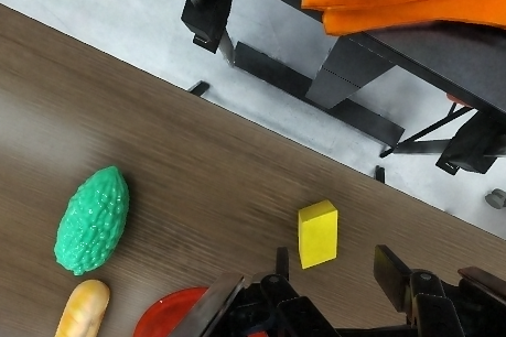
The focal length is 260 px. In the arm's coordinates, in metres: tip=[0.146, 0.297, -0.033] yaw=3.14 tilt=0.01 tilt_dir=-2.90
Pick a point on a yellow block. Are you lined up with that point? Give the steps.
Yellow block: at (325, 224)
Where the gripper would land: (321, 237)
Offset right in the picture ≈ 0.004 m
Offset up in the picture ≈ 0.011 m
Picture right, in the arm's axes = (cos(yaw), sin(yaw)) = (cos(3.14), sin(3.14)) = (-1.000, 0.002)
Picture up, in the arm's axes = (-sin(yaw), cos(yaw)) = (-0.002, -1.000)
Move = offset right * picture right + offset up * picture up = 0.004 * (-1.000, 0.002) + 0.011 * (-0.002, -1.000) = (-0.004, -0.011) m
New position = tip + move = (0.146, 0.297) + (-0.004, -0.011) = (0.142, 0.286) m
Distance to move = sqrt((-0.004)^2 + (-0.011)^2) = 0.012 m
Lined up (within 0.02 m)? 0.012 < 0.02, so yes
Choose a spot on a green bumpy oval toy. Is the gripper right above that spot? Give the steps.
Green bumpy oval toy: at (81, 251)
Where the gripper would land: (321, 237)
Offset right in the picture ≈ -0.183 m
Offset up in the picture ≈ -0.004 m
Picture right, in the arm's axes = (cos(yaw), sin(yaw)) = (cos(3.14), sin(3.14)) = (-1.000, 0.002)
Picture up, in the arm's axes = (-sin(yaw), cos(yaw)) = (-0.002, -1.000)
Move = offset right * picture right + offset up * picture up = -0.183 * (-1.000, 0.002) + (-0.004) * (-0.002, -1.000) = (0.183, 0.004) m
New position = tip + move = (0.146, 0.297) + (0.183, 0.004) = (0.329, 0.301) m
Distance to move = sqrt(0.183^2 + 0.004^2) = 0.183 m
Lined up (within 0.02 m)? 0.183 >= 0.02, so no
